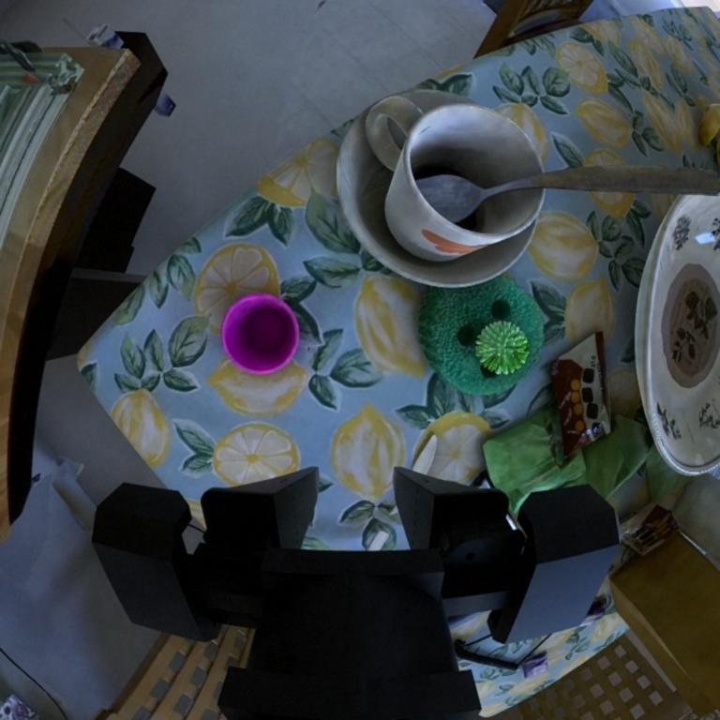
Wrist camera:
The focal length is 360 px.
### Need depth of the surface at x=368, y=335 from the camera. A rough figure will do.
Around 0.29 metres.

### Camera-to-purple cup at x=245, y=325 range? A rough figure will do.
Around 0.28 metres.

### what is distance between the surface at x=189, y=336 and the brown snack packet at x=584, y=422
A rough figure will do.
Around 0.36 metres.

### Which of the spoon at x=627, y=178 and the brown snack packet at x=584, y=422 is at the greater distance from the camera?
The brown snack packet.

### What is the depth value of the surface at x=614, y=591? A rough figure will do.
Around 0.36 metres.

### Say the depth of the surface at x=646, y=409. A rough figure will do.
Around 0.25 metres.

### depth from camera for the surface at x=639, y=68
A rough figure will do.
Around 0.26 metres.

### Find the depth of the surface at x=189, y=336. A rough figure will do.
Around 0.28 metres.

